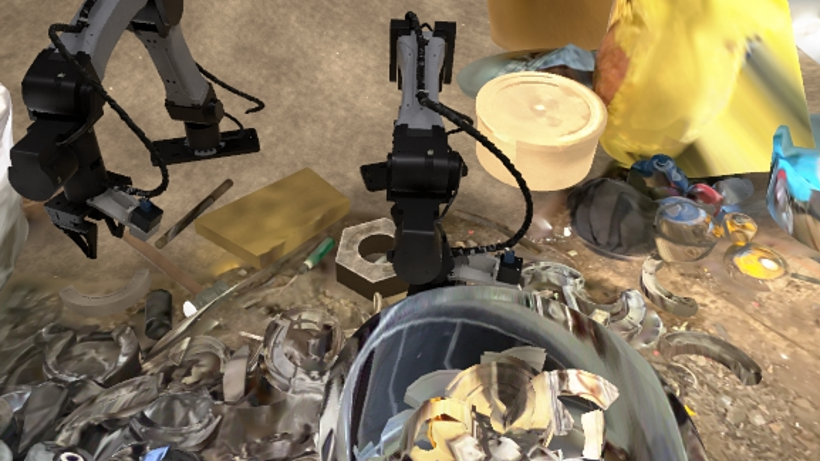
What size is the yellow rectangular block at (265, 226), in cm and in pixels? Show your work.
Physical size ≈ 22.3 cm
Edge pixels: (222, 247), (340, 192)
Size in pixels = √((340 − 222)² + (247 − 192)²) = 130 px
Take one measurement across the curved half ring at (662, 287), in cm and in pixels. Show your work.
Physical size ≈ 11.1 cm
Edge pixels: (643, 263), (685, 317)
Size in pixels = √((685 − 643)² + (317 − 263)²) = 68 px
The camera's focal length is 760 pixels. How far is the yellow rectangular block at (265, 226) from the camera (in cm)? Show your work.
Distance from the camera = focal length × physical size / size in pixels = 760 × 22.3 / 130 = 130.4 cm
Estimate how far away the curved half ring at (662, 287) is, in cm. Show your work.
Distance from the camera = focal length × physical size / size in pixels = 760 × 11.1 / 68 = 124.1 cm
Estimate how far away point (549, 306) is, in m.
0.870
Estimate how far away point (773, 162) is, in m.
1.393
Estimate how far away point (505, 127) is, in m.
1.400
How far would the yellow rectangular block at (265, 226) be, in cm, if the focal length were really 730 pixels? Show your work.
Distance from the camera = focal length × physical size / size in pixels = 730 × 22.3 / 130 = 125.2 cm
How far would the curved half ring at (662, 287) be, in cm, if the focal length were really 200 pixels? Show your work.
Distance from the camera = focal length × physical size / size in pixels = 200 × 11.1 / 68 = 32.6 cm
